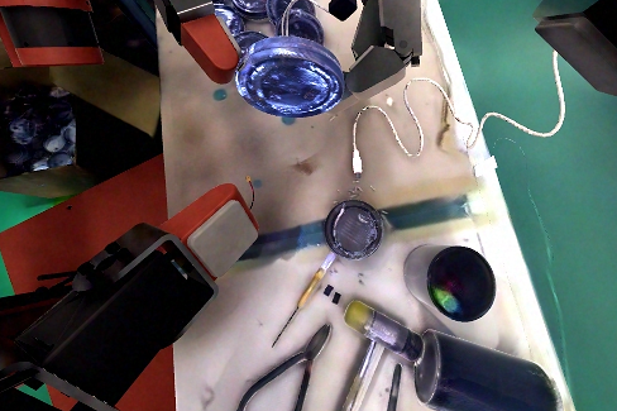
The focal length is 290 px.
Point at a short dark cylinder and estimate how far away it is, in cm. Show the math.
Location: (360, 230)
Opposite edges: (353, 199), (353, 260)
Apparent size = 260 - 199 = 61 px
True size ≈ 6.3 cm
Depth = focal length × true size / apparent size = 290 × 6.3 / 61 = 30.0 cm
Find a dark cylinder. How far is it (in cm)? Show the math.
Location: (455, 291)
Opposite edges: (434, 308), (470, 248)
Apparent size = √((470 - 434)² + (308 - 248)²) = 70 px
True size ≈ 6.4 cm
Depth = focal length × true size / apparent size = 290 × 6.4 / 70 = 26.5 cm
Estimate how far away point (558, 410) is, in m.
0.26
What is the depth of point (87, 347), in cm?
8.1
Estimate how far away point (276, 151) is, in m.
0.36
